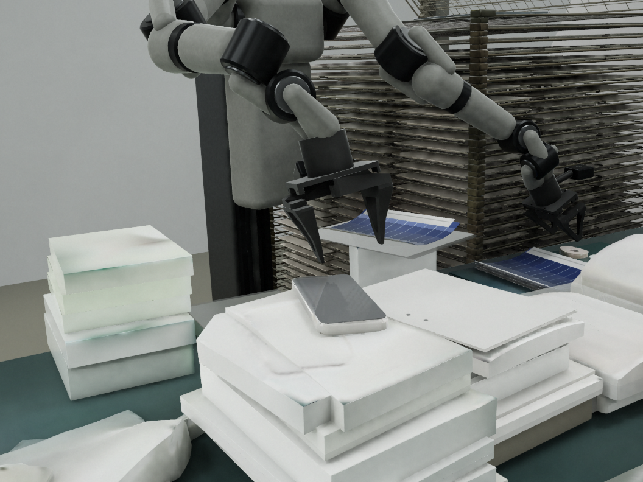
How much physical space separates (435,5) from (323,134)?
176.5cm

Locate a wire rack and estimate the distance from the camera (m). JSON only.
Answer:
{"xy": [569, 125], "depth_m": 1.721}

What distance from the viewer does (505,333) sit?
80.9 centimetres

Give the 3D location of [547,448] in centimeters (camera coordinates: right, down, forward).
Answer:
(25.1, 23.1, 83.0)

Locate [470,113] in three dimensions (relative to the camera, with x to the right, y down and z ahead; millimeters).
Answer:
(274, -234, 1363)

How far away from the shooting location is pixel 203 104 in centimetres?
155.8

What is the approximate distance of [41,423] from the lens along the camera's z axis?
0.923 metres

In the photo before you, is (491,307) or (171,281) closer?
(491,307)

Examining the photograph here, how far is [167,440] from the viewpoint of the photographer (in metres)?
0.771

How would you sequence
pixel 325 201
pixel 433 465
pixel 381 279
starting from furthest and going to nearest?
pixel 325 201
pixel 381 279
pixel 433 465

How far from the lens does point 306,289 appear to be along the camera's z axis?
2.795ft

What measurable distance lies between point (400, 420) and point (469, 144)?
3.043 feet

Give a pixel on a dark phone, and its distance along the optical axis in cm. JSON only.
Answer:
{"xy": [326, 302], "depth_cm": 81.2}

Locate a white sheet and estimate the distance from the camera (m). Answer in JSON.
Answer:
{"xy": [419, 305], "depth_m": 0.907}

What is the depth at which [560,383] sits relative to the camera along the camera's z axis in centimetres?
84.8

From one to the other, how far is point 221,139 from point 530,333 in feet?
2.945

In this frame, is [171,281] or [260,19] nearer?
[171,281]

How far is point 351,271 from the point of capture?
4.299ft

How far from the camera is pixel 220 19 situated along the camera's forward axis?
51.65 inches

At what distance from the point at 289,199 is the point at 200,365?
0.720 feet
